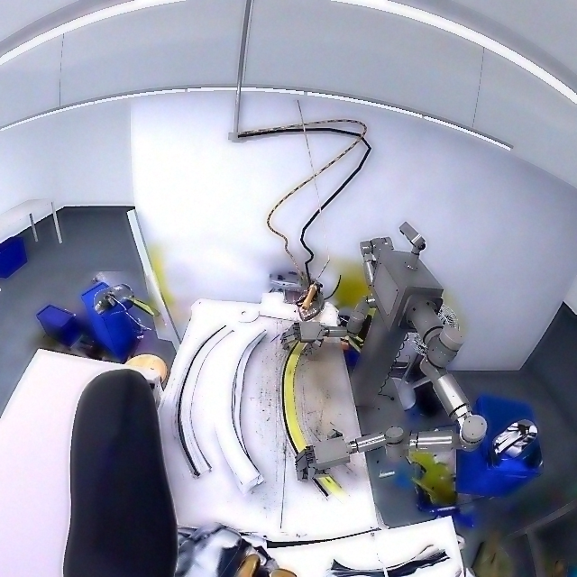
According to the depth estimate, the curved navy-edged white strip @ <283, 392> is 116 cm from the camera.
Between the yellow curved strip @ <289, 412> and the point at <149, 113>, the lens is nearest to the yellow curved strip @ <289, 412>.
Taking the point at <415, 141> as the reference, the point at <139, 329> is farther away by 104 cm.
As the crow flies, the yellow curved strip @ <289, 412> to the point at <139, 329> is 196 cm.
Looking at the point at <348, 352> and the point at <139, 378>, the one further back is the point at <348, 352>.
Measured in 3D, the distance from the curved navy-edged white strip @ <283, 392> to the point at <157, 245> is 138 cm.
